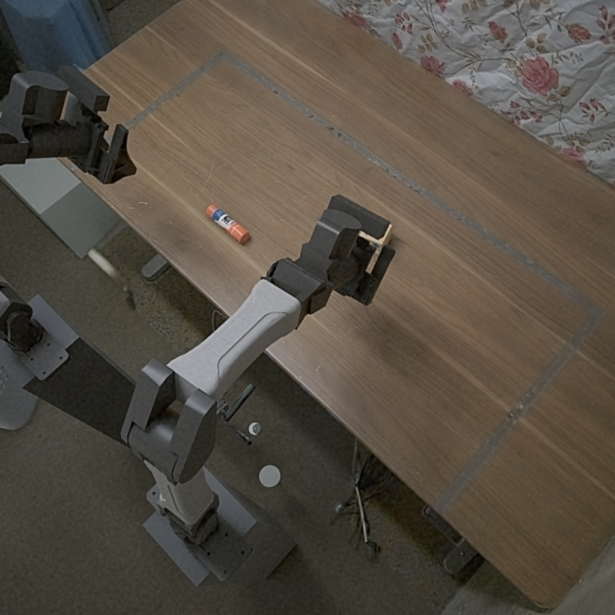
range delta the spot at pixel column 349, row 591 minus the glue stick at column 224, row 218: 0.52 m
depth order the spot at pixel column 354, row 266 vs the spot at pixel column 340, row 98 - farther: The spot at pixel column 340, row 98
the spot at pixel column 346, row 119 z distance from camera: 1.35 m
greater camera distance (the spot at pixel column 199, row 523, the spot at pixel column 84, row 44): The spot at pixel column 84, row 44
